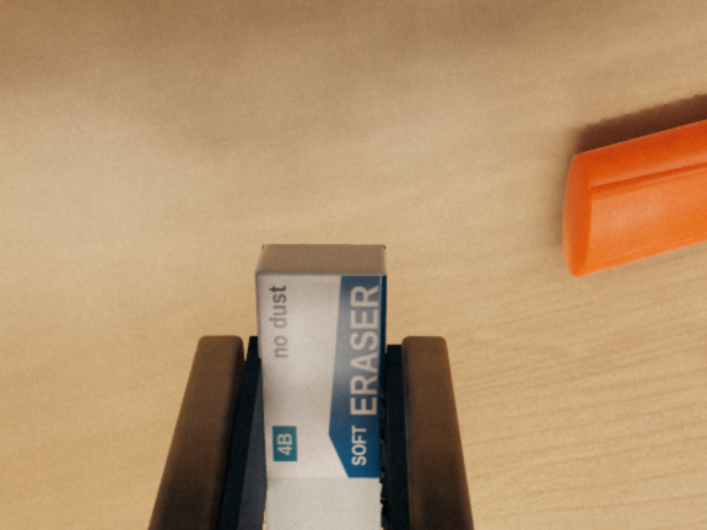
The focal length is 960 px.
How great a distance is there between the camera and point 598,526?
24.2cm

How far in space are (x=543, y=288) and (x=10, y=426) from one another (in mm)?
119

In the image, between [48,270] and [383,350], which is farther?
[48,270]

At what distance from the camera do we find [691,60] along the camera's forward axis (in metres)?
0.186

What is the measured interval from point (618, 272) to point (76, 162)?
0.374ft

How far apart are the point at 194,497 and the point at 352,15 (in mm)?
100

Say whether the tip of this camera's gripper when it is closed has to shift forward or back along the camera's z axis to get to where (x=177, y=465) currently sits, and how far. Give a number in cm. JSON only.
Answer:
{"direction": "back", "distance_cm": 2.5}

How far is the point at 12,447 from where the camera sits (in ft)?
0.696

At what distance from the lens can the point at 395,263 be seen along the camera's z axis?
0.200 meters

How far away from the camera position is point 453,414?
0.118 meters

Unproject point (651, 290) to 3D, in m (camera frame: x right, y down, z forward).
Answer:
(0.065, 0.006, 0.210)

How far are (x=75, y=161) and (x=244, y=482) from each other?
0.310 feet

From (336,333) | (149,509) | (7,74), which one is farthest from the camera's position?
(149,509)

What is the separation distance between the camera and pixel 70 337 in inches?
7.90

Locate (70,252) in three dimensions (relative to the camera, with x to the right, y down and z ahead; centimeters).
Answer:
(-5.6, -0.3, 19.1)

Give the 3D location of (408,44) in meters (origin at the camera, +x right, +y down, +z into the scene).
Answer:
(0.010, -0.041, 0.179)

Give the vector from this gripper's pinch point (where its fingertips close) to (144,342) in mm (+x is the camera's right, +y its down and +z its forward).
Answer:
(-40, -1, 67)

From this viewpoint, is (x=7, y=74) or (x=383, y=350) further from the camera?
(x=7, y=74)

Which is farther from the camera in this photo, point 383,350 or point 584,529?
point 584,529

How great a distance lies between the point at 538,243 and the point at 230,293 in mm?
65

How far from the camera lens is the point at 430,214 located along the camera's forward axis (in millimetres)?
196

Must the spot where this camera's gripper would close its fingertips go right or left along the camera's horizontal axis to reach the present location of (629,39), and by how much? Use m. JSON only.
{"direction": "right", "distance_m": 0.057}

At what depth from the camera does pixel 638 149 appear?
0.182 meters

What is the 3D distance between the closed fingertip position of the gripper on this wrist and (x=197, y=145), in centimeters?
6.7

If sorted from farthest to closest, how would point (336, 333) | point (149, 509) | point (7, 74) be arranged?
point (149, 509) → point (7, 74) → point (336, 333)

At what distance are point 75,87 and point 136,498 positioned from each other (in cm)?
9.8

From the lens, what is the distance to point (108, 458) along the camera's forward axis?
0.710ft
